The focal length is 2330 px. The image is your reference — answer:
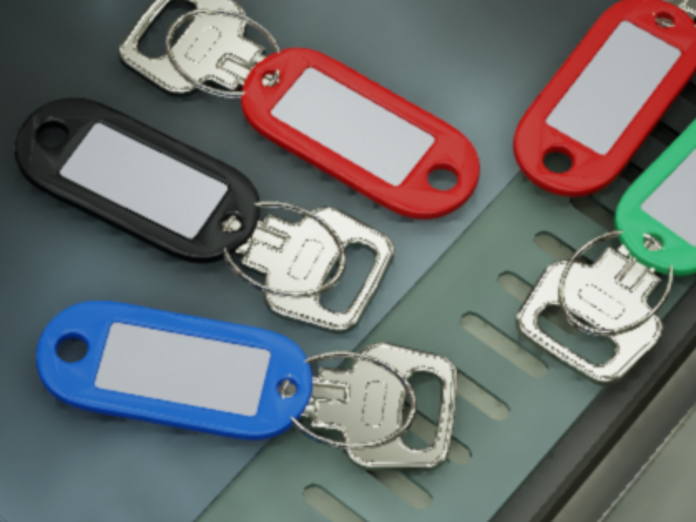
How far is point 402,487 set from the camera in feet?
1.337

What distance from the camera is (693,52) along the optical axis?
44.7 cm

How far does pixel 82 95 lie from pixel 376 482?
0.323ft

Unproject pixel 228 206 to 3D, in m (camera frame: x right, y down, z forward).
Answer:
(-0.022, -0.010, 0.429)

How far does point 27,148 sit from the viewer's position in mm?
435

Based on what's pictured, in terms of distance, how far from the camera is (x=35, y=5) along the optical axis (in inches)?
17.97

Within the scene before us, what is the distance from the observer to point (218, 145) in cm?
44.0

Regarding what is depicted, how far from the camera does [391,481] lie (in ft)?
1.339

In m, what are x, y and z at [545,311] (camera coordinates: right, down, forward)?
(0.036, 0.009, 0.425)

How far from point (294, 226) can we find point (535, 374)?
0.170ft

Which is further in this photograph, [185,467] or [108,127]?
[108,127]

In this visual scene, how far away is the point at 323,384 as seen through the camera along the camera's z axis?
0.412 m

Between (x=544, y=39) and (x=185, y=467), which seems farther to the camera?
(x=544, y=39)

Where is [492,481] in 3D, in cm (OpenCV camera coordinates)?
(2.5, 3.8, 40.6)

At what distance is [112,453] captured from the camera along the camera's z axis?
408mm

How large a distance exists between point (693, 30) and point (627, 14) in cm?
1.3

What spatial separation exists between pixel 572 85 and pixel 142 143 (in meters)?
0.082

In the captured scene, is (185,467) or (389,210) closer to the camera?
(185,467)

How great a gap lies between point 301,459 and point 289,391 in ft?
0.041

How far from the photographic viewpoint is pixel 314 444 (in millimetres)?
409
